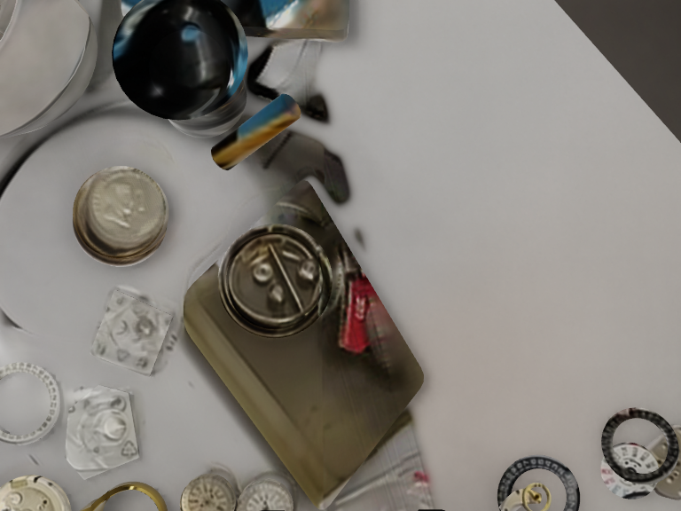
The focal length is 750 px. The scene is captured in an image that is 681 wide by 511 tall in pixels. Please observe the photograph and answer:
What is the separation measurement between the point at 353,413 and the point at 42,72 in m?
0.131

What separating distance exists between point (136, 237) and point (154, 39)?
0.060m

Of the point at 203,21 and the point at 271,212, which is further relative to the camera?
the point at 271,212

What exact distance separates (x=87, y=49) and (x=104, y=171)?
37mm

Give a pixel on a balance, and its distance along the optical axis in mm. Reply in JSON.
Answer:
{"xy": [520, 500], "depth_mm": 232}

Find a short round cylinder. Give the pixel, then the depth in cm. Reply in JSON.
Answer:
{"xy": [122, 218], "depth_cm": 23.2}

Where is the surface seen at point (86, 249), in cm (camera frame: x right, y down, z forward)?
(-8.0, -0.2, 23.7)

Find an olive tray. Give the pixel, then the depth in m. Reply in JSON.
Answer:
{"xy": [301, 309], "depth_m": 0.231}

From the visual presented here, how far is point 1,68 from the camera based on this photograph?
170 mm

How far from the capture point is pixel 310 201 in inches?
9.36

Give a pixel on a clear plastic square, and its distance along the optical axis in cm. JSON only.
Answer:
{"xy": [139, 338], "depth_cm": 23.7}

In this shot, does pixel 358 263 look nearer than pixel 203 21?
No

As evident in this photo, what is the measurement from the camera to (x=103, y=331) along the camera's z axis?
0.237m

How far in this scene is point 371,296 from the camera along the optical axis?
235 mm

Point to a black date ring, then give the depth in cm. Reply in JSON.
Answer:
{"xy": [638, 414], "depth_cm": 23.6}

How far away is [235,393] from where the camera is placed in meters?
0.232

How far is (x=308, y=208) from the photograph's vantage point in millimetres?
238

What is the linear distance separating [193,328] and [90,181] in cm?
5.6

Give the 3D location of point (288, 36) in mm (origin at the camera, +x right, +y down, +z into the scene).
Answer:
(-17, -72, 245)

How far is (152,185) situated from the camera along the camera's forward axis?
0.766 ft

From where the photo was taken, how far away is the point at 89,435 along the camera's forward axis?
0.234 meters

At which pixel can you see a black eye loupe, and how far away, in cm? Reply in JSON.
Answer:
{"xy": [175, 69], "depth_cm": 21.8}
